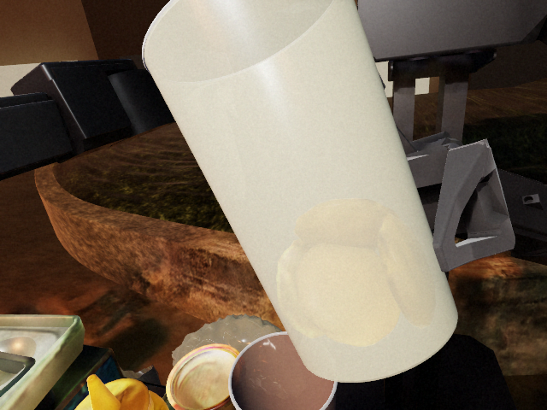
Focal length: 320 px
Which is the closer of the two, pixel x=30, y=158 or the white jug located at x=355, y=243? the white jug located at x=355, y=243
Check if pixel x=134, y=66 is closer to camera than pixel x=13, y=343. no
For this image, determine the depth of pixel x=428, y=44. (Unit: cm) 50.3 centimeters
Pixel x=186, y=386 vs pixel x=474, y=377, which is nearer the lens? pixel x=186, y=386
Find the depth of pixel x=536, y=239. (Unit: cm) 33.5 centimeters
